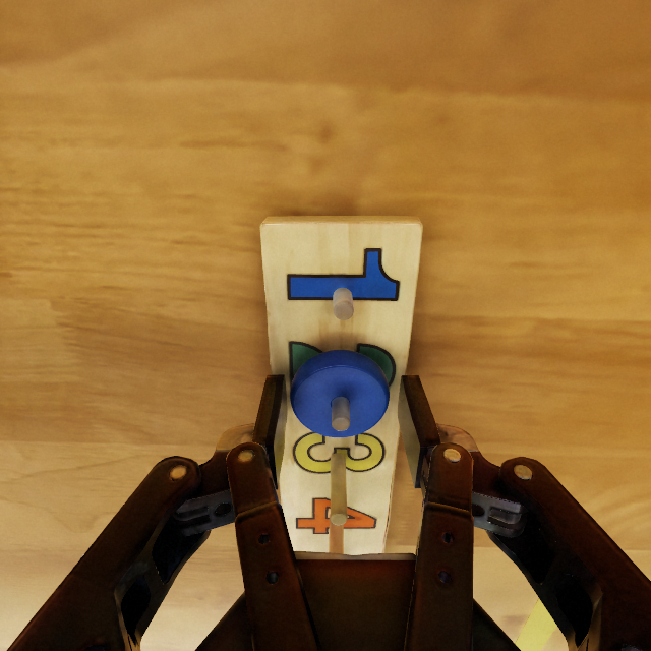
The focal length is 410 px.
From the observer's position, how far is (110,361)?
17.3 cm

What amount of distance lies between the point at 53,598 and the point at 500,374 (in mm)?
166

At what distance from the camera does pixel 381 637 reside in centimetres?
8.3

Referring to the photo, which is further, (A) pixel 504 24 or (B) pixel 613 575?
(A) pixel 504 24

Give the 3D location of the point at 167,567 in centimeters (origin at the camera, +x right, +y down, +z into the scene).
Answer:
(-4.4, 6.8, 11.5)

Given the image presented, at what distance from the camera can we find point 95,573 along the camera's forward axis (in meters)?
0.092

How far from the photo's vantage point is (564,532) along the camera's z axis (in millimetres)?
100

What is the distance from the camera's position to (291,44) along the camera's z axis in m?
0.119

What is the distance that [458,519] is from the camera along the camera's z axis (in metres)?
0.098

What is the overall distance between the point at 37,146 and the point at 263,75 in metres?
0.077

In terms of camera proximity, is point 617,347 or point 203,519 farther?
point 617,347

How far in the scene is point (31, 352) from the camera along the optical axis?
0.561ft

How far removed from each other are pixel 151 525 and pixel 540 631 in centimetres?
31.8

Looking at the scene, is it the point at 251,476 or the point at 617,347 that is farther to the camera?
the point at 617,347

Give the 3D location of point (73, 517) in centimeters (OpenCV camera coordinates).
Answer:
(-13.8, 10.5, 22.5)

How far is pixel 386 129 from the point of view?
13.0cm

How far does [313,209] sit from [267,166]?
2.1cm

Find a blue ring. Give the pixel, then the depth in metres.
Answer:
(309, 396), 0.154 metres
